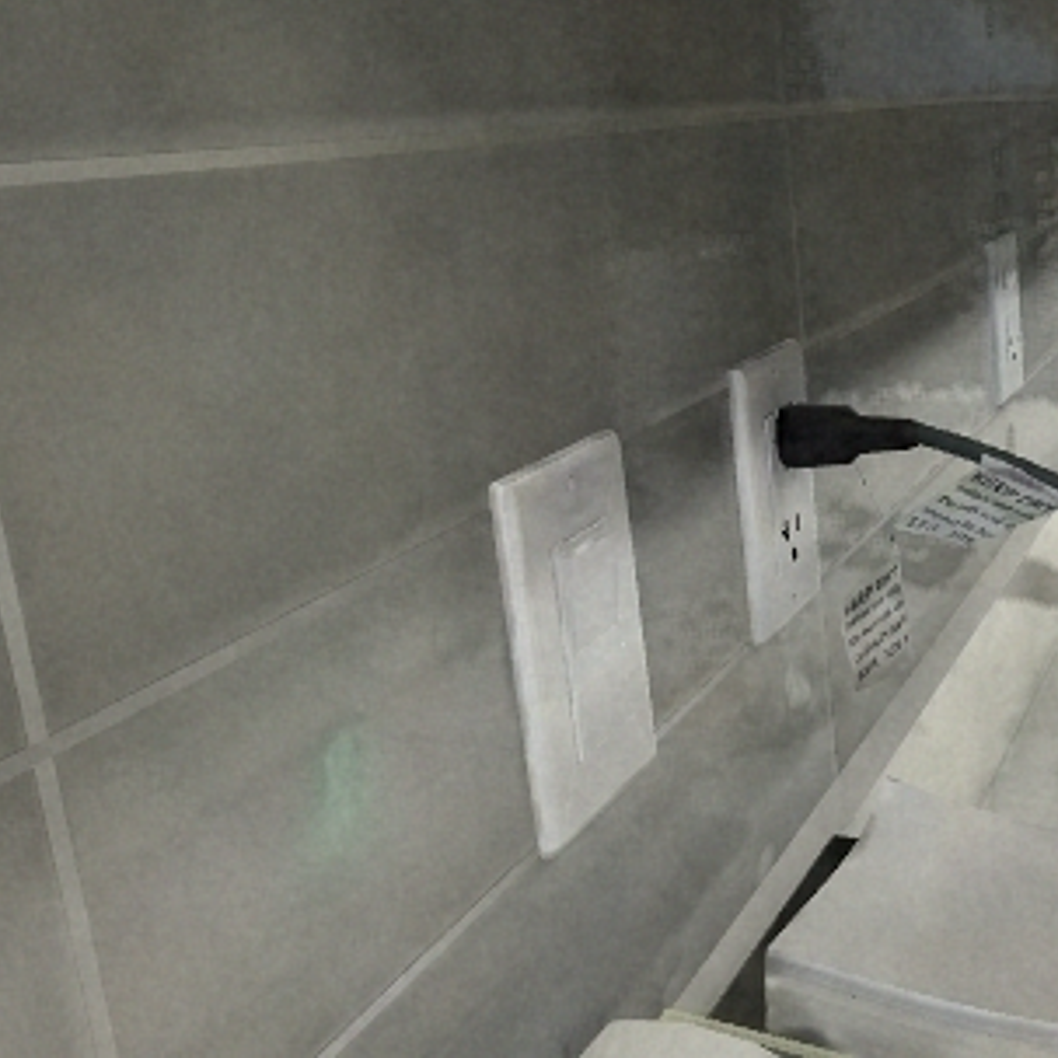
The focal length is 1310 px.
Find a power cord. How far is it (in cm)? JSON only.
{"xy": [1014, 487], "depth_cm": 50.4}
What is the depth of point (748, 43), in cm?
52.6
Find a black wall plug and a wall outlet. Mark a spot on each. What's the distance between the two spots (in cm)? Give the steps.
Black wall plug: pixel (832, 445), depth ≈ 51.9 cm
Wall outlet: pixel (762, 508), depth ≈ 52.4 cm
Gap in the image plane ≈ 3.7 cm
Depth gap = 52.4 - 51.9 = 0.5 cm
Distance = sqrt(gap in the image plane^2 + depth gap^2) = sqrt(3.7^2 + 0.5^2) = 3.7 cm
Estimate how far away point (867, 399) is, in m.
0.66
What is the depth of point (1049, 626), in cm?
97.5
